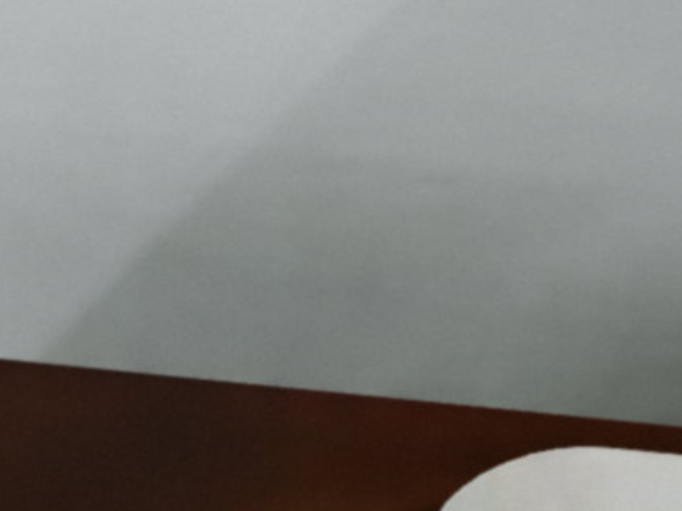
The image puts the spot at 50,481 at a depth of 0.212 m.
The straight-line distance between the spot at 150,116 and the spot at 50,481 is 0.143 m.
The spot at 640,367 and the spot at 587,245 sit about 0.040 m from each other.
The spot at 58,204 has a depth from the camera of 0.361 m.
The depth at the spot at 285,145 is 0.349 m.
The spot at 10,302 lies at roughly 0.380 m from the camera.
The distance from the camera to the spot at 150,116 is 0.345 m.
